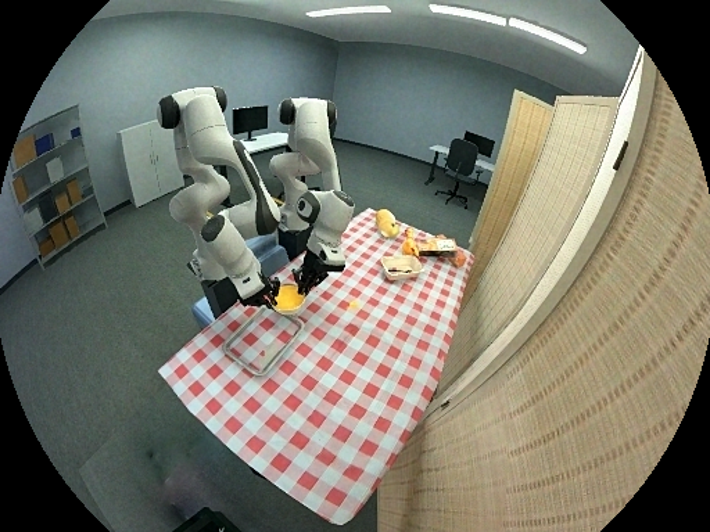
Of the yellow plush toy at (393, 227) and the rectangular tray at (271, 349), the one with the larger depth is the yellow plush toy.
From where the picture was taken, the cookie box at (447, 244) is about 1175 millimeters away.
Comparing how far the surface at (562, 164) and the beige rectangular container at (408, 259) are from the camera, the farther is the beige rectangular container at (408, 259).
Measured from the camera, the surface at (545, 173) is 744 millimeters away.
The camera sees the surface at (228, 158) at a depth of 499 millimeters.
